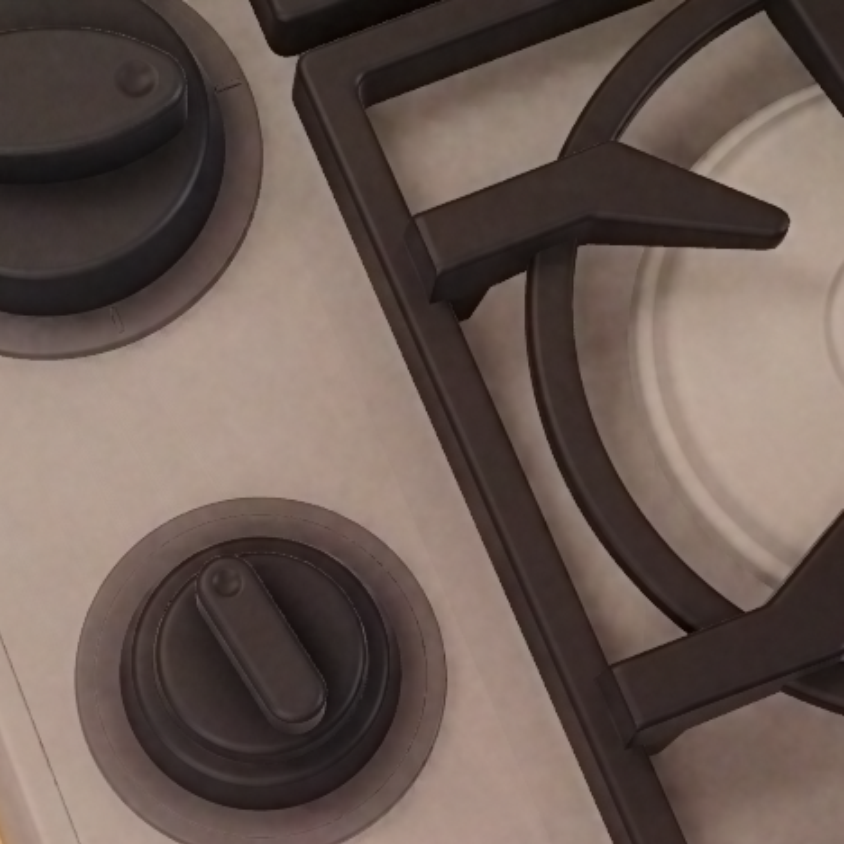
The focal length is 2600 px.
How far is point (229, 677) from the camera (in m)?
0.326
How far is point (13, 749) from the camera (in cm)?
33.9
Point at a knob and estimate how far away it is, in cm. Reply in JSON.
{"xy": [204, 660], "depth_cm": 32.6}
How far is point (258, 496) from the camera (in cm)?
34.6
